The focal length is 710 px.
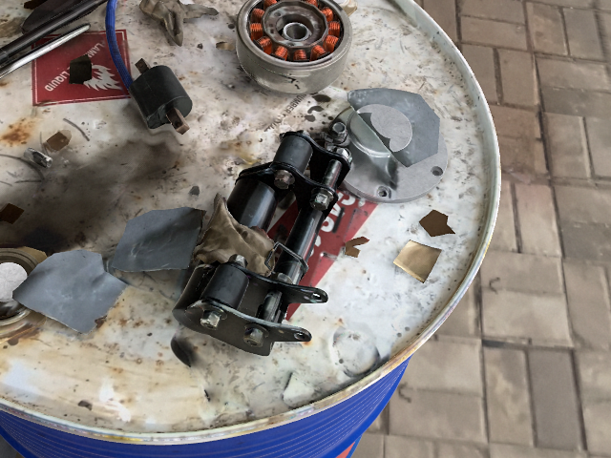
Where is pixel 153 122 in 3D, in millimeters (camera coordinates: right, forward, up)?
(-142, 659, 99)

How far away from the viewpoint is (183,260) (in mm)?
567

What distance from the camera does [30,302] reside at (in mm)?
550

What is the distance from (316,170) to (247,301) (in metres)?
0.137

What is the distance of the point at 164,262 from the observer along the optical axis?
1.879ft

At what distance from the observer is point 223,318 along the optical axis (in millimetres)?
516

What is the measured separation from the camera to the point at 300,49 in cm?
68.1

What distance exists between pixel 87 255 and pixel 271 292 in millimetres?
168

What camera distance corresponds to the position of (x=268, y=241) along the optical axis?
573 millimetres

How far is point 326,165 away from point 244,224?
0.092 m

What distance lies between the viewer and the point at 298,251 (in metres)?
0.587

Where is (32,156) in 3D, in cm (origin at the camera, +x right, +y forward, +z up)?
(-24.2, 62.7, 6.5)

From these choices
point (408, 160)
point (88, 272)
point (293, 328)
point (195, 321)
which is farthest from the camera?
point (408, 160)

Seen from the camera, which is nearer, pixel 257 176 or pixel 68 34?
pixel 257 176

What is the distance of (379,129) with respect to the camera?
26.93 inches

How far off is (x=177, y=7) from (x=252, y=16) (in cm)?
8.9

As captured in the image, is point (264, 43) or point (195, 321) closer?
point (195, 321)
